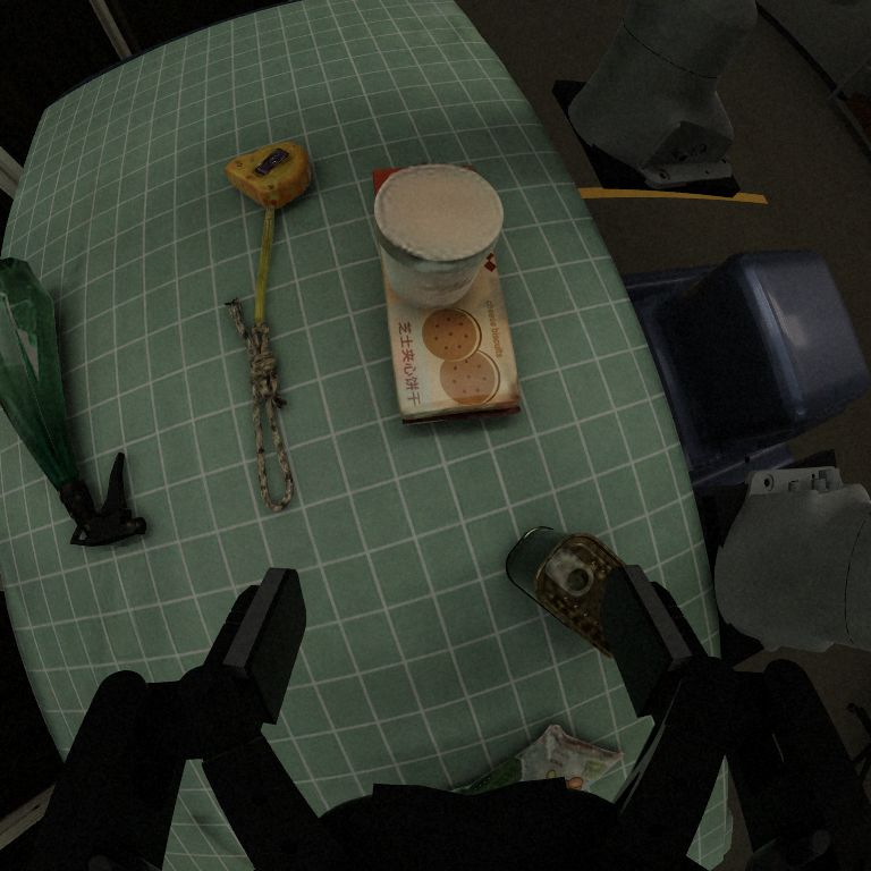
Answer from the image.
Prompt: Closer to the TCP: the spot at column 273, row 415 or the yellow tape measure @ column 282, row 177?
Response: spot at column 273, row 415

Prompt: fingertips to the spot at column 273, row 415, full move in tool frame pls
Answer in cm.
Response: left: 13.4; down: 2.3; forward: 22.2

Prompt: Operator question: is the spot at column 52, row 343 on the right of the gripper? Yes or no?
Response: No.

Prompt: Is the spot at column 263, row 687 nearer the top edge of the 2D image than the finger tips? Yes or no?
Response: No.

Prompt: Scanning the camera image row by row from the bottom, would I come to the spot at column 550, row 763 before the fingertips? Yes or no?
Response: Yes.

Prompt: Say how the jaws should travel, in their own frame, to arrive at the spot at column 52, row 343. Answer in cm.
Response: left: 36.8; up: 5.6; forward: 21.6

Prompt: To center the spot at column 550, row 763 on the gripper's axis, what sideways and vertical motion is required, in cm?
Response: right: 8.8; down: 26.8

